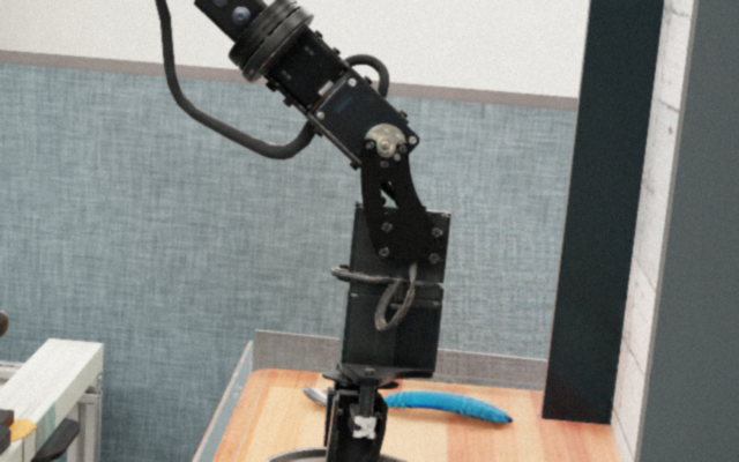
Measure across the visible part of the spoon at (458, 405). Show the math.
Physical size: about 8.0 cm
Endpoints: (388, 395), (506, 413)
Apparent size = sqrt((506 - 388)^2 + (413 - 395)^2) = 119 px
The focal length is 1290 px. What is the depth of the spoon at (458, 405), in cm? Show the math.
Distance = focal length * physical size / apparent size = 1290 * 8.0 / 119 = 86.7 cm
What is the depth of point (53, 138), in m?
0.96
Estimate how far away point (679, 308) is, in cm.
50.8
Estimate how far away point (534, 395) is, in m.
0.92
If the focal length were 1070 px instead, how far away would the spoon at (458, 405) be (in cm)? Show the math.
Distance = focal length * physical size / apparent size = 1070 * 8.0 / 119 = 71.9 cm
